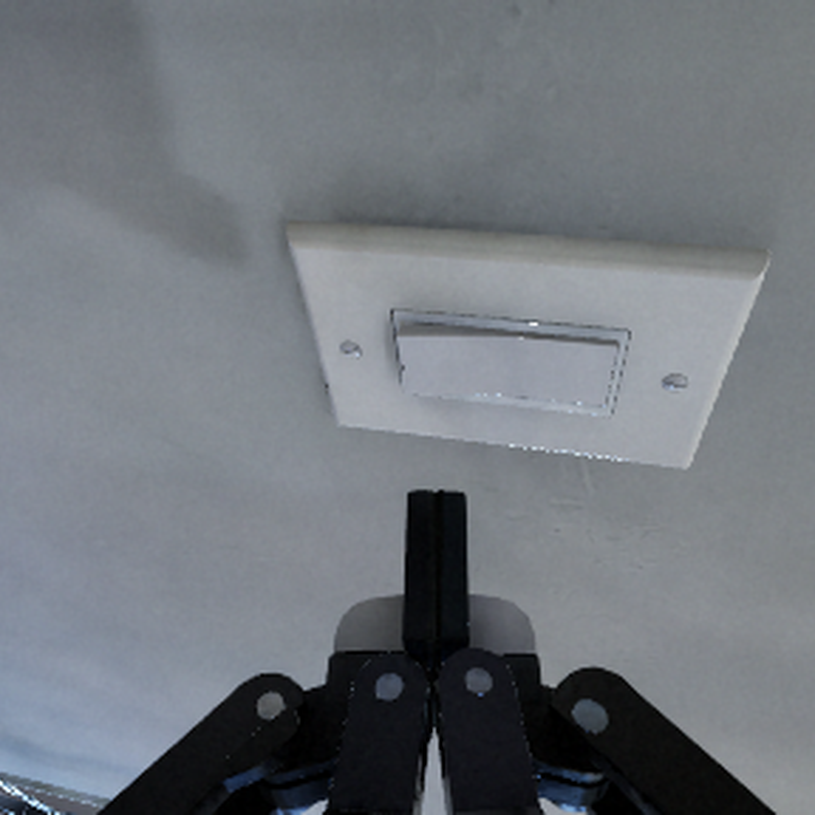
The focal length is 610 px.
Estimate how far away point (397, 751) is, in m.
0.091
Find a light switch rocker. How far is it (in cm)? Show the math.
Location: (454, 355)
Edge pixels: (399, 356), (612, 370)
Apparent size = √((612 - 399)² + (370 - 356)²) = 213 px
True size ≈ 6.1 cm
Distance from the camera = focal length · true size / apparent size = 610 · 6.1 / 213 = 17.5 cm
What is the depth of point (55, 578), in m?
0.410
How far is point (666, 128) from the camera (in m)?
0.133
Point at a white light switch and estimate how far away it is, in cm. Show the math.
Location: (403, 281)
Edge pixels: (314, 333), (732, 358)
Apparent size = √((732 - 314)² + (358 - 333)²) = 419 px
True size ≈ 12.0 cm
Distance from the camera = focal length · true size / apparent size = 610 · 12.0 / 419 = 17.5 cm
